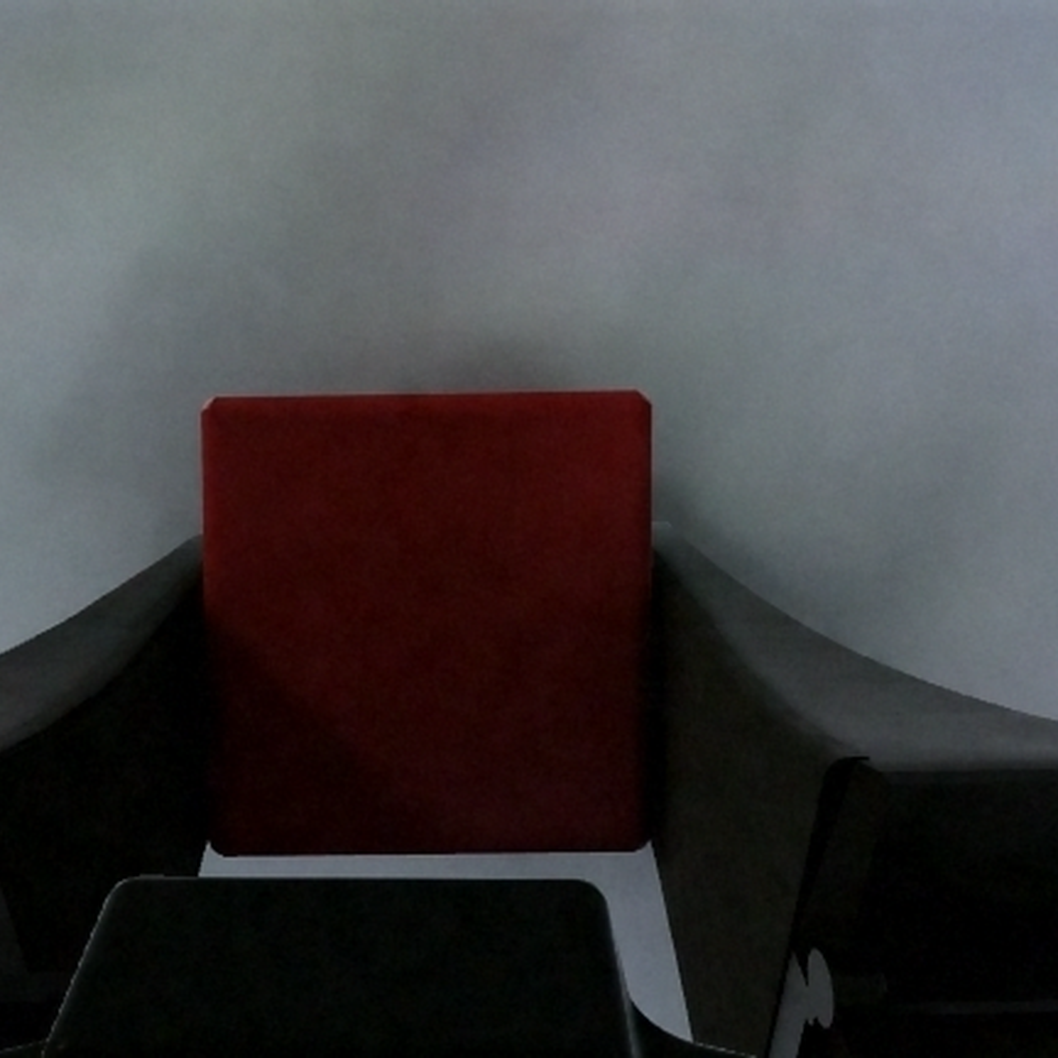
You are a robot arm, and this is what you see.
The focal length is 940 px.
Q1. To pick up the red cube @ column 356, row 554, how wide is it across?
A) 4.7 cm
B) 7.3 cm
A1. A

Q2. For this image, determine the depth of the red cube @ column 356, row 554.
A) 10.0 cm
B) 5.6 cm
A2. A

